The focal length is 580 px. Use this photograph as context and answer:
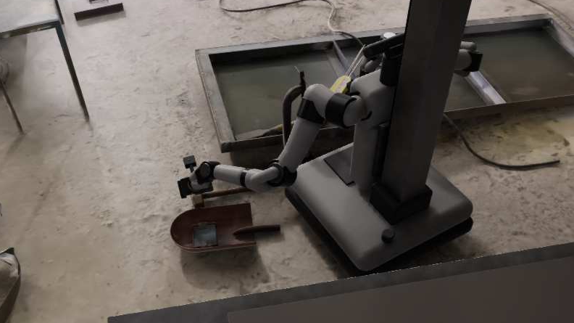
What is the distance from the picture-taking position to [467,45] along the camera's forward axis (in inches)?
79.01

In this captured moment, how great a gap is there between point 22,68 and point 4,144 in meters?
0.554

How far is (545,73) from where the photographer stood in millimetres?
2751

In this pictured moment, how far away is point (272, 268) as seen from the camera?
2.024m

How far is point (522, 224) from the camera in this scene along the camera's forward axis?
85.25 inches

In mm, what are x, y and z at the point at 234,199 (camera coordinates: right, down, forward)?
(-203, 148, 2242)

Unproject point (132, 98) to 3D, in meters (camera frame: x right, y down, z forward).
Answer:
(-0.715, -0.293, 2.673)

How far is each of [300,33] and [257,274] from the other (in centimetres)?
149.5

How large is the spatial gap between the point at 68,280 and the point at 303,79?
43.18 inches

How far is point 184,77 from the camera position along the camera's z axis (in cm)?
278.4

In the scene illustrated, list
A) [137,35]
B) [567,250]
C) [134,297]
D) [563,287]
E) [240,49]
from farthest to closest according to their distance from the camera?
[137,35] → [240,49] → [134,297] → [567,250] → [563,287]

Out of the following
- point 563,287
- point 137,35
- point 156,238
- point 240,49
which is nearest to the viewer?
point 563,287

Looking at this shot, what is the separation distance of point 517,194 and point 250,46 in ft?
4.259

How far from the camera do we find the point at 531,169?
2.360 m

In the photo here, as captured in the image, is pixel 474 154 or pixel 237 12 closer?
pixel 474 154

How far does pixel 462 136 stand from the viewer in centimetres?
238.0

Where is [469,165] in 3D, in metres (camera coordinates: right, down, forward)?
(0.732, 0.014, 2.376)

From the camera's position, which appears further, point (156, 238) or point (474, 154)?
point (474, 154)

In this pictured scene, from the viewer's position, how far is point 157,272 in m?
2.010

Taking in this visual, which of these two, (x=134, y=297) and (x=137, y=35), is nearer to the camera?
(x=134, y=297)

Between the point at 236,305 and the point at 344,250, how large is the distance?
2.358 feet

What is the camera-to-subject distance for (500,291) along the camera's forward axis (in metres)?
1.230

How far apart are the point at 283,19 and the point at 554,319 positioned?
7.521 feet
